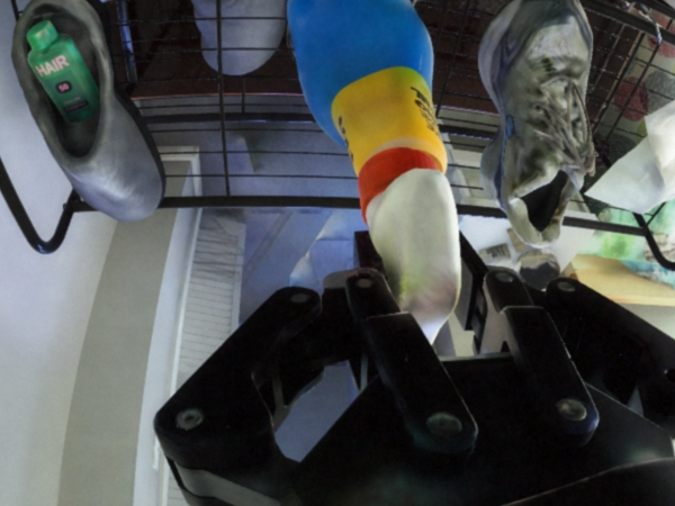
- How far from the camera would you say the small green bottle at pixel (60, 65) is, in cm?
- Looks like 29.8 centimeters.
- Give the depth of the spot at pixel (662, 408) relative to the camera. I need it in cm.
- Depth: 8.2 centimeters.
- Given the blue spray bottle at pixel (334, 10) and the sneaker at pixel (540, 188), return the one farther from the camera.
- The sneaker is the more distant one.
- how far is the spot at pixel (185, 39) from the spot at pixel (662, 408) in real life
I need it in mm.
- Roughly 748 millimeters.
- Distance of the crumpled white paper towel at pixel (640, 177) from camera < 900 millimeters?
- yes
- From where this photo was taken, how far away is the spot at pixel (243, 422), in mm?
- I'd say 83 millimeters.
